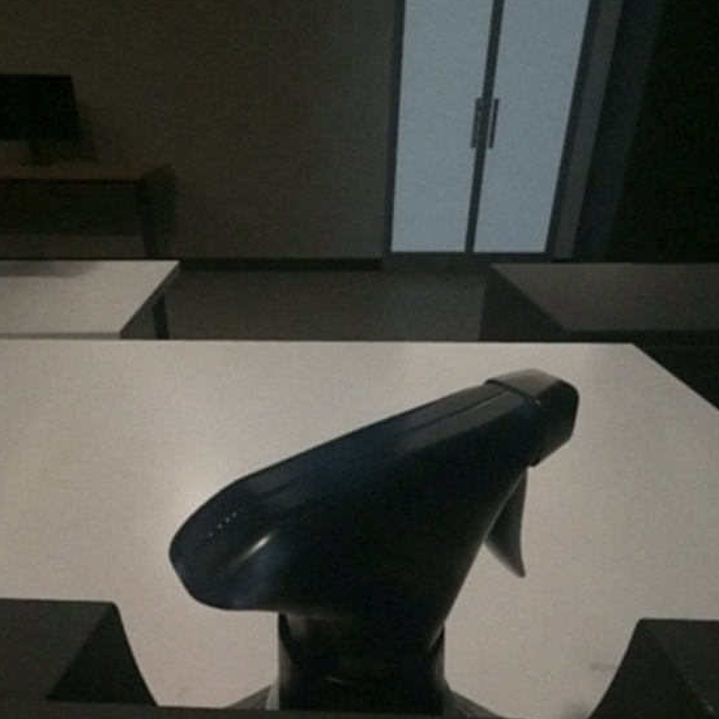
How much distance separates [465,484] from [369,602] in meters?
0.02

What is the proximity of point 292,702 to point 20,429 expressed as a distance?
1.850ft

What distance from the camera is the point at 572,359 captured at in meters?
0.75

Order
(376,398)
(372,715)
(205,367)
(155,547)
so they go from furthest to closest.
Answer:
(205,367)
(376,398)
(155,547)
(372,715)

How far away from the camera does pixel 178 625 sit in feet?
1.12

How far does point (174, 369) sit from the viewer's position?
683mm

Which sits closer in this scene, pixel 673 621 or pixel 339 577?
pixel 673 621

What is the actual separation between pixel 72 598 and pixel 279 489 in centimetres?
36.8

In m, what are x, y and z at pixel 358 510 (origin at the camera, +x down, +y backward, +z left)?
(0.021, -0.075, 0.000)

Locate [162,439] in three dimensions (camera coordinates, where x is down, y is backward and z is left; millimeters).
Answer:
(82, -538, 202)

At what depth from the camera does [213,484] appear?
0.47m

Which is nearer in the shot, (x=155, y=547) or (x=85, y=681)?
(x=85, y=681)

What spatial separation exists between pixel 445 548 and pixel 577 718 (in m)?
0.29

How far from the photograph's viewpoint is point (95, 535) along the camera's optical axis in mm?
412

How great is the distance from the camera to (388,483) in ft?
0.26

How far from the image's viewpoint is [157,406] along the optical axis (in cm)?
59.7

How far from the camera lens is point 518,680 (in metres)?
0.32

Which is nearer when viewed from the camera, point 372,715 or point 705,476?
point 372,715

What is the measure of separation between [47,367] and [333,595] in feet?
2.37

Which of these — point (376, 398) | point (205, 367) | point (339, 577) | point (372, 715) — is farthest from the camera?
point (205, 367)

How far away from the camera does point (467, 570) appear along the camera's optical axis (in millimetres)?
94

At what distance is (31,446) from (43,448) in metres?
0.01

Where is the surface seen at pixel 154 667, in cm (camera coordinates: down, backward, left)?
(18.6, -31.6, 12.4)
